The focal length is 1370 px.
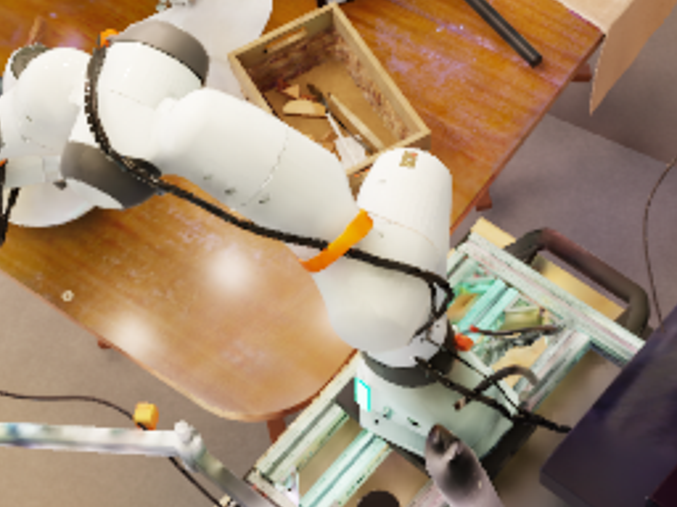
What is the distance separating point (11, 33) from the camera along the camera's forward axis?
7.722 ft

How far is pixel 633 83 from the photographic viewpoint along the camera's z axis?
124.57 inches

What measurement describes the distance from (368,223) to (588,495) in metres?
0.492

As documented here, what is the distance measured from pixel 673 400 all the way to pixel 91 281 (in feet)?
2.879

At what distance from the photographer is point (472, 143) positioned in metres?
2.152

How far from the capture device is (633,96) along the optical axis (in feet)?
10.317

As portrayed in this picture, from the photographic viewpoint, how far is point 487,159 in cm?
213.4

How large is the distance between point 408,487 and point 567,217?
50.07 inches

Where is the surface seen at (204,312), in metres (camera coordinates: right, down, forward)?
(-0.197, 0.088, 2.038)

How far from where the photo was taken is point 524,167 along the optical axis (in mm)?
3064

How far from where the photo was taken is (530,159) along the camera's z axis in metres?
3.073

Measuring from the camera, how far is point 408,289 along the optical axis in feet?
4.934

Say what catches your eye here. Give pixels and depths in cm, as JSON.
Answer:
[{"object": "wooden crate", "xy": [305, 62], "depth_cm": 222.7}]

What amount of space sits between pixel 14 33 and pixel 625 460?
127.9 centimetres

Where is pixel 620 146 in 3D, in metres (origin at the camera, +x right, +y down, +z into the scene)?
(0.630, -0.239, 3.067)
